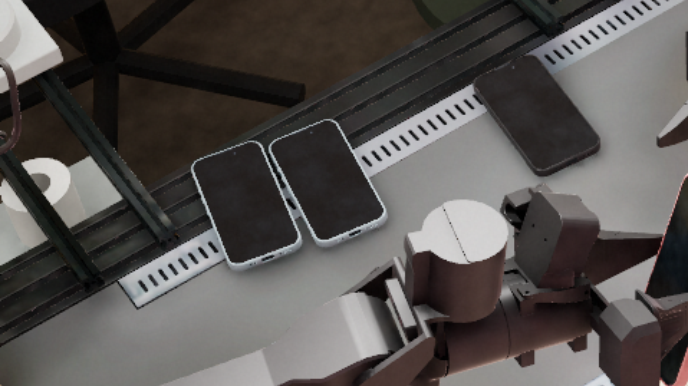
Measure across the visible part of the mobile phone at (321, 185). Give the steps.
Real size ≈ 7.6 cm
Opposite edges: (294, 200), (361, 165)
Size in the image = √((361 − 294)² + (200 − 165)²) = 76 px
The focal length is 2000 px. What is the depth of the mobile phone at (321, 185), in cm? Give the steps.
Depth = focal length × real size ÷ size in the image = 2000 × 7.6 ÷ 76 = 200.0 cm
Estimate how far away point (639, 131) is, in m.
1.958
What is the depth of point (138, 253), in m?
1.944
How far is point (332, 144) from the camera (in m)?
1.979
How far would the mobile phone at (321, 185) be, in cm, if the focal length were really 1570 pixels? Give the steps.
Depth = focal length × real size ÷ size in the image = 1570 × 7.6 ÷ 76 = 157.0 cm
